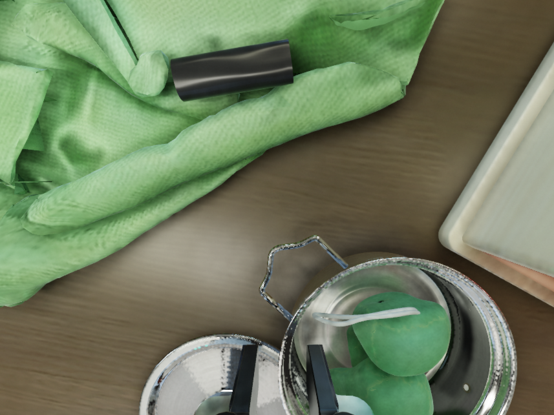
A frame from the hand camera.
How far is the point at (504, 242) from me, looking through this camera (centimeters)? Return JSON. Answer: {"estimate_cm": 9.9}
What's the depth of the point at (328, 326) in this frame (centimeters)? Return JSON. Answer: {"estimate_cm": 13.6}
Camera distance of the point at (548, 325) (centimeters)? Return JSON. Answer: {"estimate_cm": 13.5}
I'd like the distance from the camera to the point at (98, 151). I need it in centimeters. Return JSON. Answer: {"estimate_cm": 12.3}
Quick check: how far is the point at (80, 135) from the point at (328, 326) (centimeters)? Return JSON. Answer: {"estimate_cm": 16.0}
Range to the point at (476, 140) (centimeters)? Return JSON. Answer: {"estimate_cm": 12.4}
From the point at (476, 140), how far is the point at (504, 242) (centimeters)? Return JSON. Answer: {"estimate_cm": 5.5}
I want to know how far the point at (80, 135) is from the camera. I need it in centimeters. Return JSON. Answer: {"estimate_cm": 12.3}
